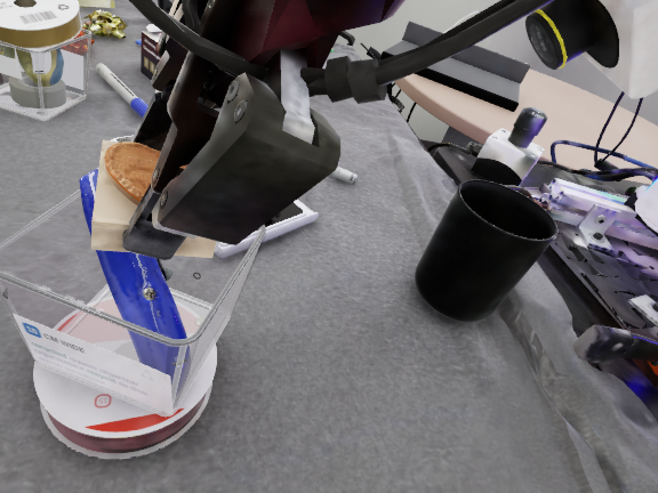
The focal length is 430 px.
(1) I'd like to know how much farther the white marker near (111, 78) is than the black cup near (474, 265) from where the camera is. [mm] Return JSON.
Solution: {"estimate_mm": 202}
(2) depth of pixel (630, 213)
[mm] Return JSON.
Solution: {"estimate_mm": 562}
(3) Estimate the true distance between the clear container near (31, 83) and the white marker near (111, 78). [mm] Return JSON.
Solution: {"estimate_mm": 143}
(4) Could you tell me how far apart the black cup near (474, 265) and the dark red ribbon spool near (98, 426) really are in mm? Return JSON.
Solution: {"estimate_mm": 277}
